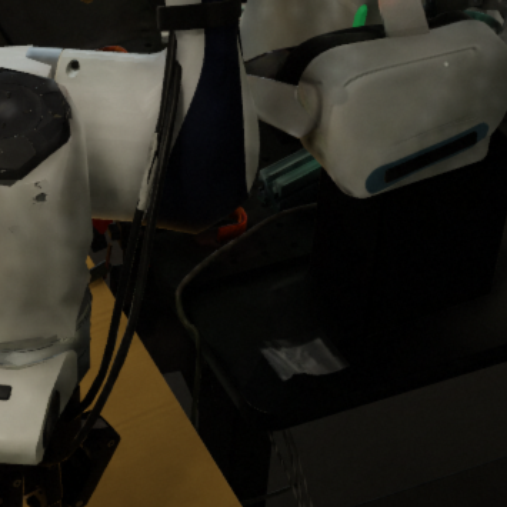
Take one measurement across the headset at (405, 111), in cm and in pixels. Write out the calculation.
Physical span ≈ 11.0 cm
Edges: (377, 24), (427, 177)
Span in pixels = √((427 - 377)² + (177 - 24)²) = 161 px
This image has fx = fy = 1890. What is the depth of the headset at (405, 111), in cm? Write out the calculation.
Distance from the camera = focal length × physical span / span in pixels = 1890 × 11.0 / 161 = 129.1 cm
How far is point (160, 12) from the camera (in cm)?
103.3
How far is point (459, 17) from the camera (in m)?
1.300
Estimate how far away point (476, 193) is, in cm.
133.3
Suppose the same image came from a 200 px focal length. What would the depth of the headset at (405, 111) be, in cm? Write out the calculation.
Distance from the camera = focal length × physical span / span in pixels = 200 × 11.0 / 161 = 13.7 cm
